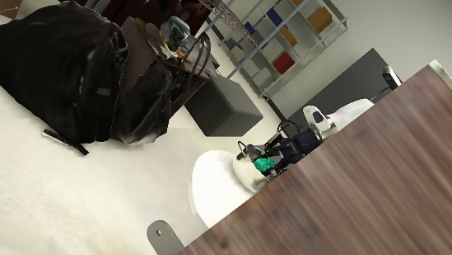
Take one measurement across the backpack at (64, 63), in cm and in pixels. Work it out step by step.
Physical span ~ 45.3 cm
Edge pixels: (20, 104), (111, 22)
Span in pixels = sqrt((111 - 20)**2 + (104 - 22)**2) = 122 px
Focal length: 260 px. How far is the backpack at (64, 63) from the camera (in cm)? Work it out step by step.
Depth = focal length * physical span / span in pixels = 260 * 45.3 / 122 = 96.5 cm
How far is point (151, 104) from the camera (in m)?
1.100
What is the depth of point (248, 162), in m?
0.653
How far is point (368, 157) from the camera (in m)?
0.364
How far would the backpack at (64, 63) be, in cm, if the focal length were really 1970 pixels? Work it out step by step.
Depth = focal length * physical span / span in pixels = 1970 * 45.3 / 122 = 731.5 cm
